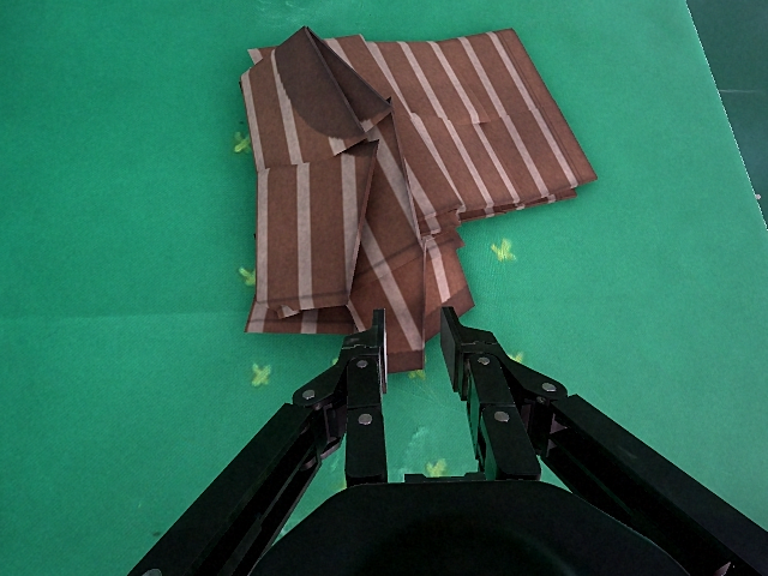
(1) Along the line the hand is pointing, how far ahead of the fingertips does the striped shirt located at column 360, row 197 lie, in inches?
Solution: 0.8 in.
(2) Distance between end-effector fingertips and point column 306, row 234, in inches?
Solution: 2.8 in.
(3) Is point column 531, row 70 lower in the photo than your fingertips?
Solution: Nope.
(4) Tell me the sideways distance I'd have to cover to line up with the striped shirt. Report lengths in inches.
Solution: Left 1.0 in.
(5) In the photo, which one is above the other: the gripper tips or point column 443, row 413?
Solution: The gripper tips.
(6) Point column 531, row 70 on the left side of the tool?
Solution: Nope.
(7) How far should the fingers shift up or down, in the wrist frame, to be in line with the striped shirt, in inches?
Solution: Up 2.3 in.
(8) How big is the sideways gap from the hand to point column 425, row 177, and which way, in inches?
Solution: Right 0.4 in.
